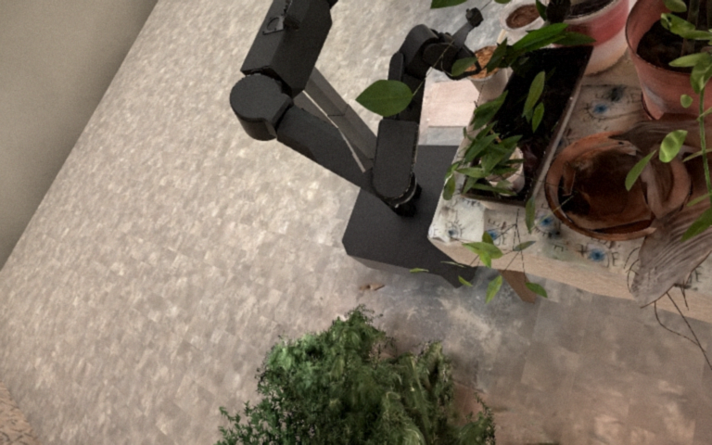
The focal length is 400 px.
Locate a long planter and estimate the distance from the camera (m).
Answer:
(556, 90), 0.938 m

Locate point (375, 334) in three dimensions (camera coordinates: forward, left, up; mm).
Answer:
(1637, -82, -462)

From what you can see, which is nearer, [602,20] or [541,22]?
[602,20]

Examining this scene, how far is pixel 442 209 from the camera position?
1.069 metres

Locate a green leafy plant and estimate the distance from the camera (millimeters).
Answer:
(391, 99), 775 millimeters

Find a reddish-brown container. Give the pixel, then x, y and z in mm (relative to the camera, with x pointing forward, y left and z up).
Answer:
(629, 212), at (760, -526, 19)

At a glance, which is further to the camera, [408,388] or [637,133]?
[408,388]

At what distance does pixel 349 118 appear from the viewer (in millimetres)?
1336

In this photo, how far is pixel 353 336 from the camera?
161.0 cm

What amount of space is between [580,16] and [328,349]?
141.5 cm

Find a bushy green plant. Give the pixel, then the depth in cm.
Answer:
(332,411), 113.4 cm

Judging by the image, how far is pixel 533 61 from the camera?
2.876ft

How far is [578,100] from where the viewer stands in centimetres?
98.8

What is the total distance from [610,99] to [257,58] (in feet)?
2.781

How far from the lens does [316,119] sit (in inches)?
35.48

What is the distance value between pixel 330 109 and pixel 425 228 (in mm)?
688

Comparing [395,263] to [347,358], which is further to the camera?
[395,263]

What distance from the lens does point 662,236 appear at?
0.719m

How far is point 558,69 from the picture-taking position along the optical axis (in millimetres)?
965

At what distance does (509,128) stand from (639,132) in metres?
0.276

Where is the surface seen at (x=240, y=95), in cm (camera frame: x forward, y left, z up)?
(89.6, 26.1, 28.8)
